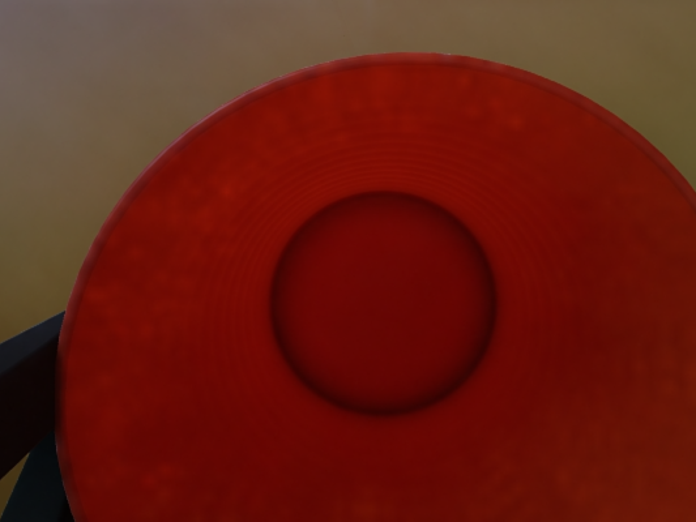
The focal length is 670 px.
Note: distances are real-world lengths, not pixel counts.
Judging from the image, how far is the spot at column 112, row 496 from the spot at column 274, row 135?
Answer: It's about 1.8 in.
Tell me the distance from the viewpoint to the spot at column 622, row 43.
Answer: I'd say 5.8 in.
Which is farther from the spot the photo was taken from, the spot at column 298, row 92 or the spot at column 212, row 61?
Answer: It would be the spot at column 212, row 61.
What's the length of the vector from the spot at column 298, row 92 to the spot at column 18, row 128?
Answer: I'd say 4.2 in.
